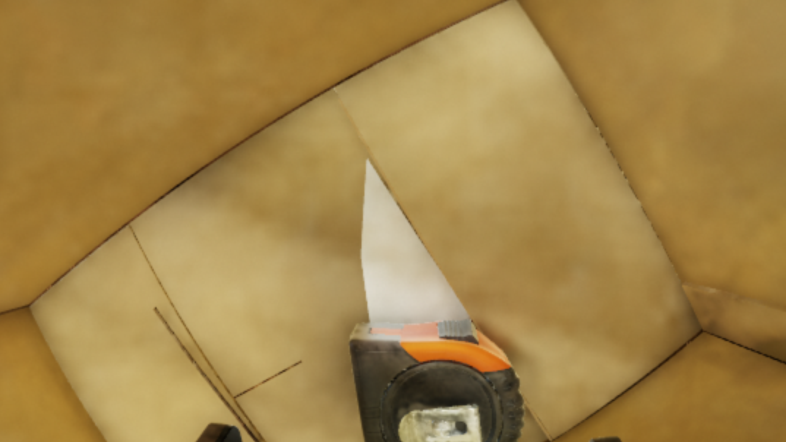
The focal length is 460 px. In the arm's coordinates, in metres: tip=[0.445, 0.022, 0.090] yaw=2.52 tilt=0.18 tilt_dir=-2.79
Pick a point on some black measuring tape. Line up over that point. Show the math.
Black measuring tape: pixel (438, 423)
Spot straight below the gripper: (411, 362)
Offset right in the picture: about 0.010 m
Offset up in the picture: about -0.026 m
Picture right, in the arm's axes = (cos(yaw), sin(yaw)) = (cos(2.52), sin(2.52)) = (-0.813, 0.582)
Picture up, in the arm's axes = (-sin(yaw), cos(yaw)) = (-0.582, -0.813)
Move = offset right * picture right + offset up * picture up = 0.010 * (-0.813, 0.582) + (-0.026) * (-0.582, -0.813) = (0.007, 0.027) m
New position = tip + move = (0.445, 0.022) + (0.007, 0.027) = (0.452, 0.049) m
Length of the move = sqrt(0.007^2 + 0.027^2) = 0.028 m
Lined up already (within 0.02 m)? 0.028 >= 0.02, so no
